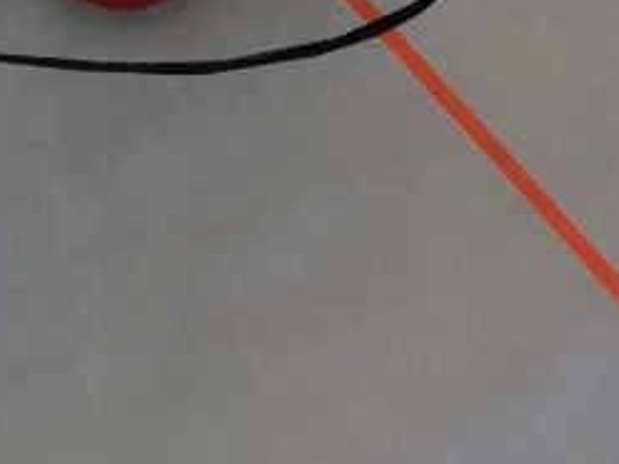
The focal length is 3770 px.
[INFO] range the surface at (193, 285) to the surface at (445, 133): 8.6 cm.
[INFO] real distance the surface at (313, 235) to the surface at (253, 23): 6.8 cm.
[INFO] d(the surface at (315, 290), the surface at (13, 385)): 8.5 cm.
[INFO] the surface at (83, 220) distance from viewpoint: 99.2 cm.
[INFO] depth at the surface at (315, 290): 99.2 cm.
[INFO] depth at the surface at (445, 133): 102.3 cm.
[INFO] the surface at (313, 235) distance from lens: 100.0 cm.
